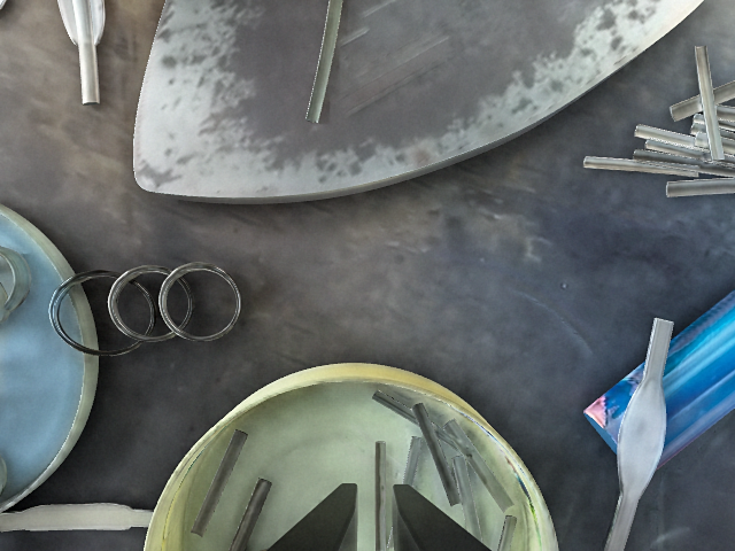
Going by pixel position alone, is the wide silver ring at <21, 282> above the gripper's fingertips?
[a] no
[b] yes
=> [b] yes
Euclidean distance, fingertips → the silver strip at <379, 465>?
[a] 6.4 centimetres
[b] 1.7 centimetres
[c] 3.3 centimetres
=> [b] 1.7 centimetres
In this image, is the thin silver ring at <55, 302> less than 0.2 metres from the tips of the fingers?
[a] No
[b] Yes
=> [b] Yes
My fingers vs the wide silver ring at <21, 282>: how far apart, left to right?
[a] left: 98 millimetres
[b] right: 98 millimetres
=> [a] left: 98 millimetres
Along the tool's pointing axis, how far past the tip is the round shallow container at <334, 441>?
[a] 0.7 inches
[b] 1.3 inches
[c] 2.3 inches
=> [a] 0.7 inches
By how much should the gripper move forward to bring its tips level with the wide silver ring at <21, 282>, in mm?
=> 14 millimetres
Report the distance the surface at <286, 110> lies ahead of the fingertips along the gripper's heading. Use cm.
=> 1.2 centimetres
